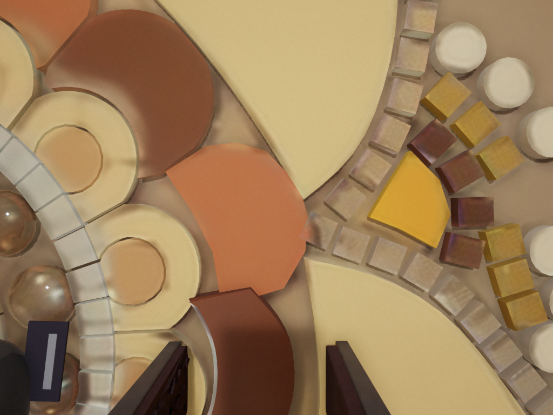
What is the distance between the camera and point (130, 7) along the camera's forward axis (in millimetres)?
99

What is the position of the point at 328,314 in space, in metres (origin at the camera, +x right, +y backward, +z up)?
(0.015, -0.097, -0.031)

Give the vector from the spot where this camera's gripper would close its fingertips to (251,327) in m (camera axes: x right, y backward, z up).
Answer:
(-0.002, -0.001, 0.014)

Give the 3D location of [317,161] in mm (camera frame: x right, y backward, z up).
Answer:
(12, -96, 13)

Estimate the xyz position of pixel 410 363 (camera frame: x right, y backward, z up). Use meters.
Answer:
(0.040, -0.097, -0.046)

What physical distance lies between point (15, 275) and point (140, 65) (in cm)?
7.4

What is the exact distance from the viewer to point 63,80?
96mm

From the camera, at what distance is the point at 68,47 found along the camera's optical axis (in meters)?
0.095

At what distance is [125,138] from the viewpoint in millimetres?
96

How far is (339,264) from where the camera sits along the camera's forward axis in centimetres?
10.0

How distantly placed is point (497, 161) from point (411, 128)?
2.6 centimetres

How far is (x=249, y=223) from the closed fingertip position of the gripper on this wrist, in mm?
44

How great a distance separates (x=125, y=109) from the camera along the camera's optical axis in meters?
0.096

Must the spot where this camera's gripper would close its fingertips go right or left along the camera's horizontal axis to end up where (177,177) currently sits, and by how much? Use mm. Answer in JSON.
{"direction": "left", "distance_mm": 24}

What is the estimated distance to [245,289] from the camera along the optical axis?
0.095 metres

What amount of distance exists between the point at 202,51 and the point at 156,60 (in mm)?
14

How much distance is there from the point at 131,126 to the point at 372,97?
0.071 meters

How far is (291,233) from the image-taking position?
9.7cm

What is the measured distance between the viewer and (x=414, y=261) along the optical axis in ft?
0.317

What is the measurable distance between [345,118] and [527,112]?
5.6cm

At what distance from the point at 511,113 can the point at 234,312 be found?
103 millimetres
